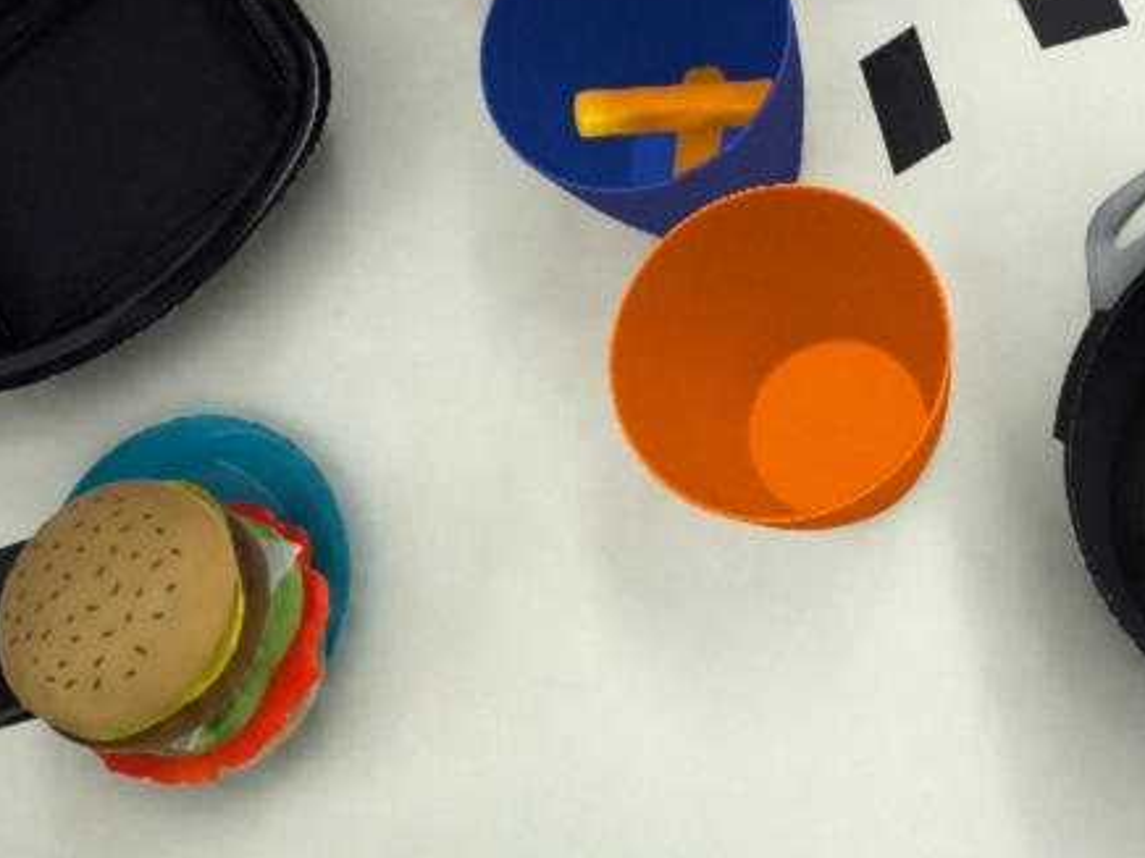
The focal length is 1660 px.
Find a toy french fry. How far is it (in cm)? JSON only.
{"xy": [670, 116], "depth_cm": 44.1}
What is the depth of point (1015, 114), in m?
0.452
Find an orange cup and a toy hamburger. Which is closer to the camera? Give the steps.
Orange cup: at (752, 392), depth: about 44.7 cm
Toy hamburger: at (166, 615), depth: about 40.3 cm
Comparison: 40.3 < 44.7
Closer to the camera: toy hamburger
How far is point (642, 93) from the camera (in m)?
0.442
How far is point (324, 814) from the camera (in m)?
0.455
